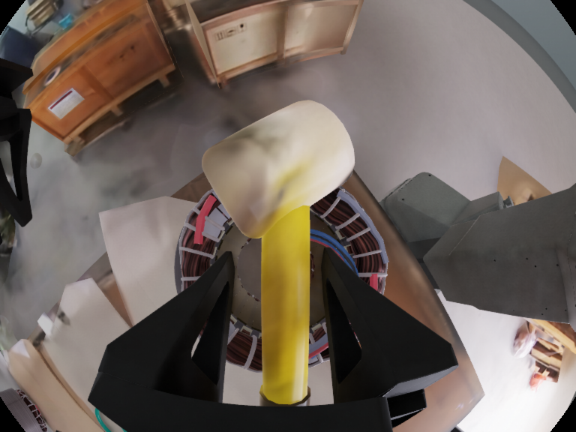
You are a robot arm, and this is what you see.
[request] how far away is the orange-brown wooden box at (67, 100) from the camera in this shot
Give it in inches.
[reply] Its depth is about 30 in.
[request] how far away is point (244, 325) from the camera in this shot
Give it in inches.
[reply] Its depth is about 5 in.
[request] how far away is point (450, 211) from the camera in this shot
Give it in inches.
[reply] Its depth is about 27 in.
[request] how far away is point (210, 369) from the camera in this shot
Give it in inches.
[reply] Its depth is about 3 in.
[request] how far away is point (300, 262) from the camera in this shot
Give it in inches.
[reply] Its depth is about 4 in.
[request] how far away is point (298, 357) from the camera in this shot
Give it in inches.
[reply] Its depth is about 4 in.
